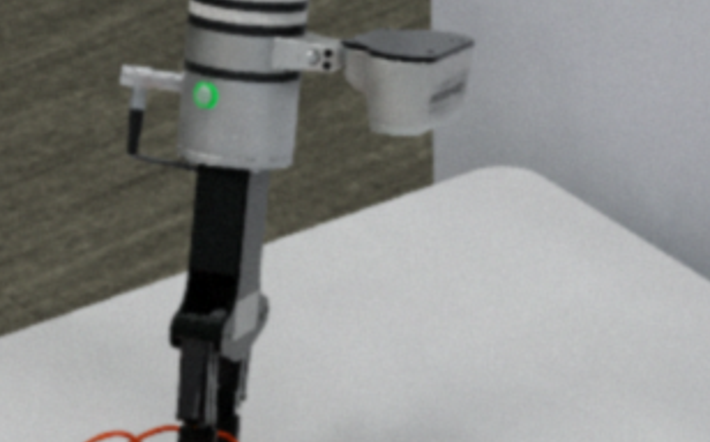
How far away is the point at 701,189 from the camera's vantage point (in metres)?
3.723

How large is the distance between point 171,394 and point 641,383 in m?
0.238

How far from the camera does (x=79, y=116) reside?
5307 millimetres

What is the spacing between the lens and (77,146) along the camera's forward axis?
17.289ft

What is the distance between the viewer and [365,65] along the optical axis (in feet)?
11.186

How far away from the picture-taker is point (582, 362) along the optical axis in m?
3.619

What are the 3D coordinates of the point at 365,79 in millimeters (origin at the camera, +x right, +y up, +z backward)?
(5, 68, -3411)

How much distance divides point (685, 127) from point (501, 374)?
191 millimetres

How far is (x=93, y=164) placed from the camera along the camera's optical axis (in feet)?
17.213

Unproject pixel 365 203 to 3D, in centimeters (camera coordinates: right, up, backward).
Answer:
(0.8, 1.3, -519.2)

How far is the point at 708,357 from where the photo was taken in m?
3.621

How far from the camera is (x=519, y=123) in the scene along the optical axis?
3834 mm

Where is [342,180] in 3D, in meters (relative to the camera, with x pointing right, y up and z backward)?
(-0.009, 0.030, -5.220)

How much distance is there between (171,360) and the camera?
362.8 cm
